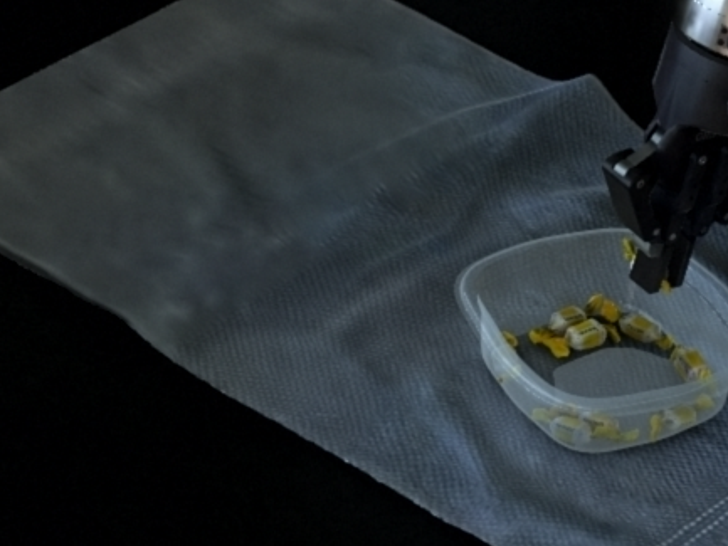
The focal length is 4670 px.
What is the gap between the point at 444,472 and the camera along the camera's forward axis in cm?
281.0

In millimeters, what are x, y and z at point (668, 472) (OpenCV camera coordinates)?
(185, 122, 2841)

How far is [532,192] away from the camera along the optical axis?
3.060 meters

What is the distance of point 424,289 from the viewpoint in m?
2.951

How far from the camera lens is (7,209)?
2981 millimetres

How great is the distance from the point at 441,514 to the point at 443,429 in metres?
0.082

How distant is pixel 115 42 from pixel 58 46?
39 mm

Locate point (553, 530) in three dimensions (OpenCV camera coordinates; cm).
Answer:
(11.3, 15.3, 277.1)

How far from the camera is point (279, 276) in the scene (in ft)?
9.696

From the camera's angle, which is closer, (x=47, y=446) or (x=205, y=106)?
(x=47, y=446)

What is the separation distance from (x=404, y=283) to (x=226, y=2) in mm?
341

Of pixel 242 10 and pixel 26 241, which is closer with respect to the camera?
pixel 26 241

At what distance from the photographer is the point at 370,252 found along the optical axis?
2.980 metres

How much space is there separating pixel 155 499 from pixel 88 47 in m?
0.475

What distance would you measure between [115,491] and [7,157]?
1.116ft

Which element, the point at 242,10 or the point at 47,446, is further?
the point at 242,10

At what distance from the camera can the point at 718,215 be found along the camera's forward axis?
2831mm

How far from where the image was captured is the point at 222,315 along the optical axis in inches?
114.81

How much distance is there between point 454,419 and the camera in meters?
2.856

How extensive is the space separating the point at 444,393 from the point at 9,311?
0.275m

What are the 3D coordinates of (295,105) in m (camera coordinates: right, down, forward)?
(-0.046, -0.112, 3.114)
